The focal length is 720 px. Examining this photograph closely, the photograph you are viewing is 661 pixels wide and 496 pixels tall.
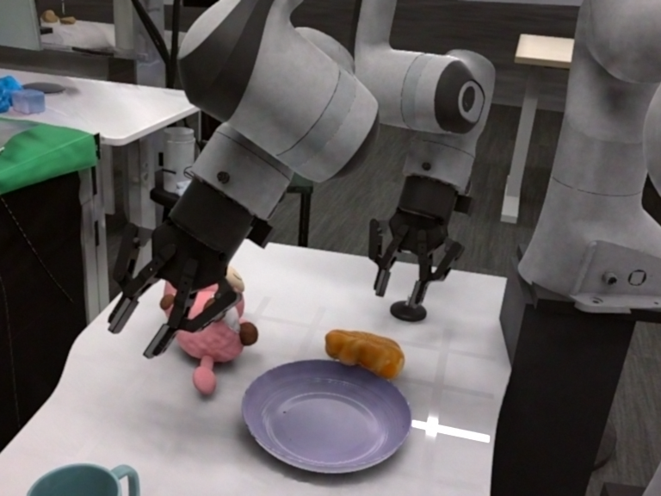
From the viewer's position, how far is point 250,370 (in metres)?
0.94

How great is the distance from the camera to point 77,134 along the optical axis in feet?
4.93

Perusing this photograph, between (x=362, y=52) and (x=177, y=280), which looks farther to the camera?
(x=362, y=52)

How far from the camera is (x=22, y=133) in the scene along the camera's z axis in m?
1.47

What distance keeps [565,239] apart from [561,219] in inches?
1.04

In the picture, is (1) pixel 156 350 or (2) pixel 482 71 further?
(2) pixel 482 71

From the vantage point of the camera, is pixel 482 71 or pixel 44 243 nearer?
pixel 482 71

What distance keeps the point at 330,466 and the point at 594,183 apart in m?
0.46

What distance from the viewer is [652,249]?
3.015ft

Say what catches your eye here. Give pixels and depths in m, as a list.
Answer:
- purple plate (324, 430): 0.834 m

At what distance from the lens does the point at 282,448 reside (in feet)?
2.62

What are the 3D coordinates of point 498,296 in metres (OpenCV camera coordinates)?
(0.271, 0.079, 1.183)

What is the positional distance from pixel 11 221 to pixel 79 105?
2.020 ft

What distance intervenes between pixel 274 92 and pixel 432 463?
0.46 meters

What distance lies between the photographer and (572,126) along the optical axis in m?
0.90

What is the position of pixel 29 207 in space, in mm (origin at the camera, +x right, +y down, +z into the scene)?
(-577, -77, 1356)

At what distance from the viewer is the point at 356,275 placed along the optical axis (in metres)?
1.21

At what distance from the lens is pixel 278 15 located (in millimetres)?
554
